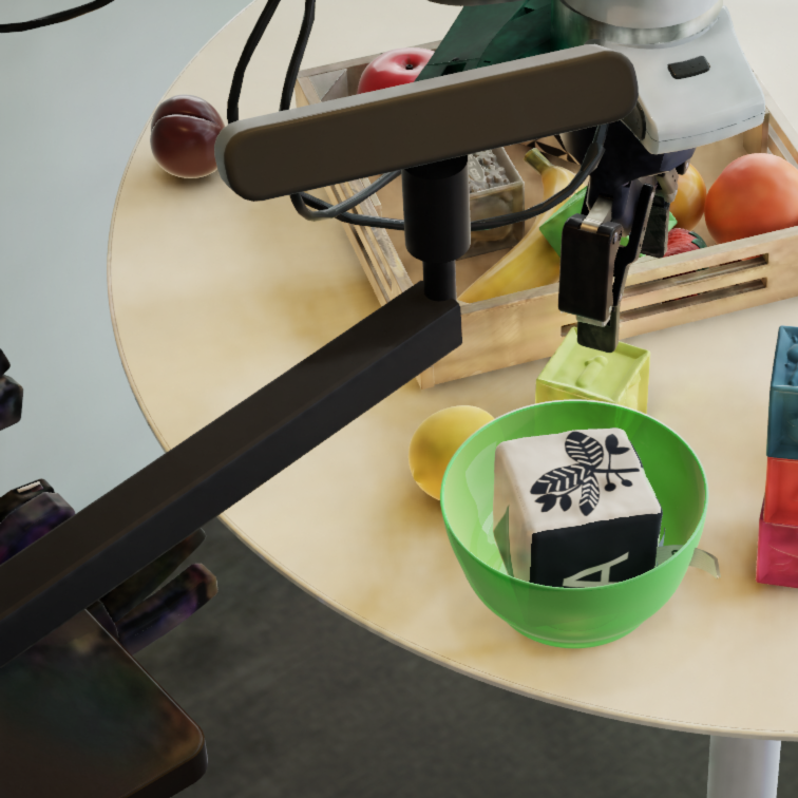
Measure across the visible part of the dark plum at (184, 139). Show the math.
Real size ≈ 5.7 cm
Edges: (178, 177), (193, 95)
Size in pixels = √((193 − 178)² + (177 − 95)²) = 83 px
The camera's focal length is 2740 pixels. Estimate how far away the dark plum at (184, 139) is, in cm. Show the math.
Distance from the camera = focal length × real size ÷ size in pixels = 2740 × 5.7 ÷ 83 = 188.2 cm
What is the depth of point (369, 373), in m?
1.151
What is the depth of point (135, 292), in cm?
180.2
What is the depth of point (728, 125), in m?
1.359
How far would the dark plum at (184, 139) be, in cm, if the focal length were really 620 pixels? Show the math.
Distance from the camera = focal length × real size ÷ size in pixels = 620 × 5.7 ÷ 83 = 42.6 cm
